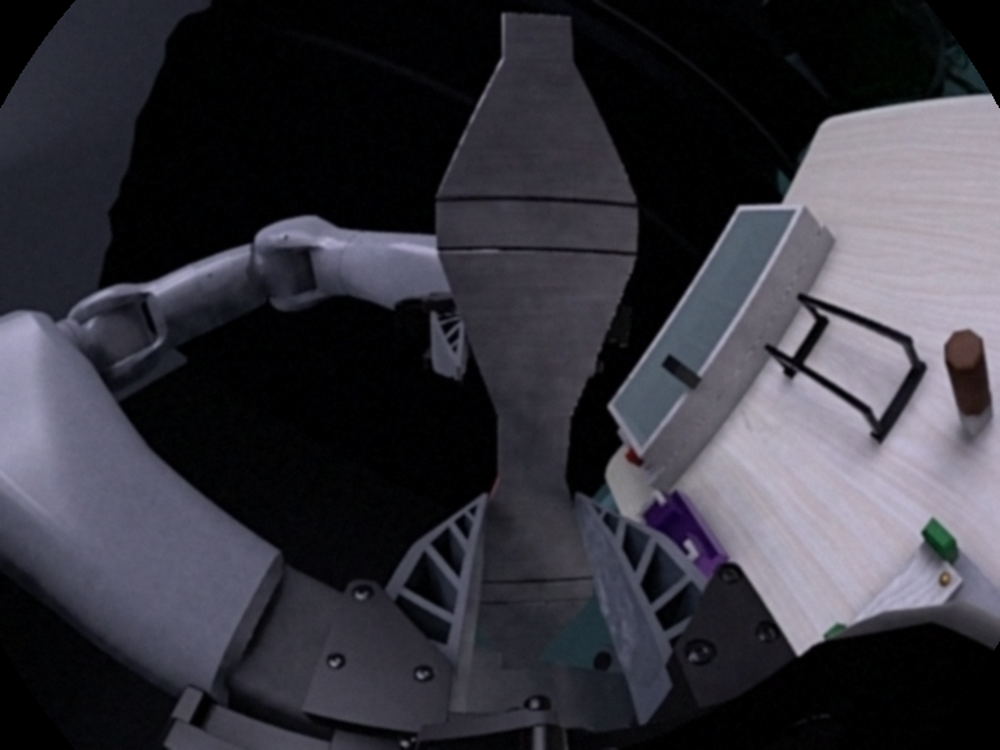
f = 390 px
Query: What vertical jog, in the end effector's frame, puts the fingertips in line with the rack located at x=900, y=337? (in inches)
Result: 2.2 in up
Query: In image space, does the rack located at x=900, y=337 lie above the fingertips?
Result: yes
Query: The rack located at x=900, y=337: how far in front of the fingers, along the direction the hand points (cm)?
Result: ~4.0 cm
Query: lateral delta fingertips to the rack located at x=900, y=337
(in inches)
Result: 9.4 in to the right
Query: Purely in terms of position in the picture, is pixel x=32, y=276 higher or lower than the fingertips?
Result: higher
